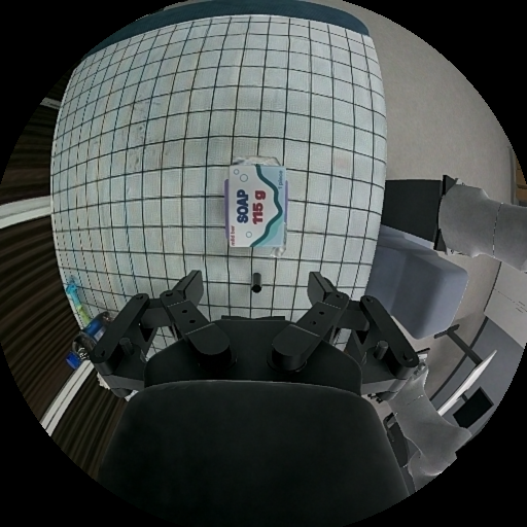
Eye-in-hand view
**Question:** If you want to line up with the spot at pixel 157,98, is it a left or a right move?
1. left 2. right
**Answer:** 1

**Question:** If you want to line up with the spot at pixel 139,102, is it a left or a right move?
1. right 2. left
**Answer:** 2

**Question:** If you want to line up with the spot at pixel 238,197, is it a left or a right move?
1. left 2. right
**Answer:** 1

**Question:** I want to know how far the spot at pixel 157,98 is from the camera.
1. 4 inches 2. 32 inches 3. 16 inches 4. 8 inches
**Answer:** 4

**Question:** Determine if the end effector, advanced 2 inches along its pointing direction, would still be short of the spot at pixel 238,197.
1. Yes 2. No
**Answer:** 2

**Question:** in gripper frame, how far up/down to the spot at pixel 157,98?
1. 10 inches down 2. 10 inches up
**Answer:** 2

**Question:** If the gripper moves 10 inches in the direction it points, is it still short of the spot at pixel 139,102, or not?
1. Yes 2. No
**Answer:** 2

